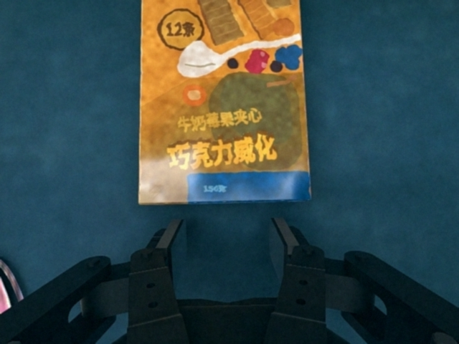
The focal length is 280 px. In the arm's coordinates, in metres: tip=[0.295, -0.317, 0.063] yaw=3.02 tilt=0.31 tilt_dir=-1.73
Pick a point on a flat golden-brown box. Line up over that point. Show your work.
Flat golden-brown box: pixel (248, 101)
Going straight down, the gripper lands at: (227, 235)
Gap right in the image ≈ 0.012 m
Gap up in the image ≈ 0.071 m
Image right, in the arm's axes = (cos(yaw), sin(yaw)) = (cos(3.02), sin(3.02)) = (-0.993, 0.121)
Image up, in the arm's axes = (-sin(yaw), cos(yaw)) = (-0.121, -0.993)
Move = gap right × image right + gap up × image up = 0.012 × (-0.993, 0.121) + 0.071 × (-0.121, -0.993) = (-0.021, -0.069) m
Target = tip + move = (0.295, -0.317) + (-0.021, -0.069) = (0.274, -0.386) m
Length of the move = √((-0.021)² + (-0.069)²) = 0.072 m
Already lined up (within 0.02 m)? 0.072 ≥ 0.02, so no
